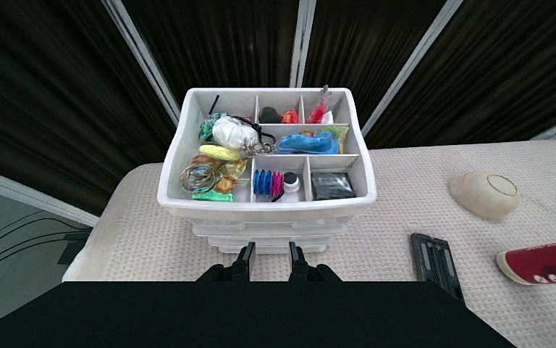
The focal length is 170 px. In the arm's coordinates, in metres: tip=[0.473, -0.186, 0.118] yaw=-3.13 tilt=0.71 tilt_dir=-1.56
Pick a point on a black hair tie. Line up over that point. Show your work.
Black hair tie: pixel (258, 128)
Going straight down, the gripper lands at: (273, 266)
Offset right in the picture ≈ -0.016 m
Offset up in the picture ≈ 0.116 m
Picture right, in the arm's axes = (cos(yaw), sin(yaw)) = (cos(-3.13), sin(-3.13)) = (-1.000, -0.012)
Picture up, in the arm's axes = (-sin(yaw), cos(yaw)) = (0.012, -1.000)
Move = offset right × picture right + offset up × picture up = -0.016 × (-1.000, -0.012) + 0.116 × (0.012, -1.000) = (0.017, -0.116) m
Goal = tip + move = (0.473, -0.186) + (0.017, -0.116) = (0.490, -0.302) m
Length of the move = √(0.017² + (-0.116)²) = 0.117 m
Already lined up (within 0.02 m)? 0.117 ≥ 0.02, so no
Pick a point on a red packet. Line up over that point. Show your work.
Red packet: pixel (313, 117)
Going straight down, the gripper lands at: (273, 266)
Offset right in the picture ≈ 0.050 m
Offset up in the picture ≈ 0.140 m
Picture right, in the arm's axes = (cos(yaw), sin(yaw)) = (cos(-3.13), sin(-3.13)) = (-1.000, -0.012)
Picture up, in the arm's axes = (-sin(yaw), cos(yaw)) = (0.012, -1.000)
Move = offset right × picture right + offset up × picture up = 0.050 × (-1.000, -0.012) + 0.140 × (0.012, -1.000) = (-0.048, -0.141) m
Goal = tip + move = (0.473, -0.186) + (-0.048, -0.141) = (0.425, -0.327) m
Length of the move = √((-0.048)² + (-0.141)²) = 0.149 m
Already lined up (within 0.02 m)? 0.149 ≥ 0.02, so no
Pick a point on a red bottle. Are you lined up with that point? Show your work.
Red bottle: pixel (544, 256)
Going straight down, the gripper lands at: (273, 266)
Offset right in the picture ≈ 0.424 m
Offset up in the picture ≈ 0.008 m
Picture right, in the arm's axes = (cos(yaw), sin(yaw)) = (cos(-3.13), sin(-3.13)) = (-1.000, -0.012)
Picture up, in the arm's axes = (-sin(yaw), cos(yaw)) = (0.012, -1.000)
Move = offset right × picture right + offset up × picture up = 0.424 × (-1.000, -0.012) + 0.008 × (0.012, -1.000) = (-0.424, -0.013) m
Goal = tip + move = (0.473, -0.186) + (-0.424, -0.013) = (0.049, -0.199) m
Length of the move = √((-0.424)² + (-0.013)²) = 0.424 m
Lined up (within 0.02 m)? 0.424 ≥ 0.02, so no
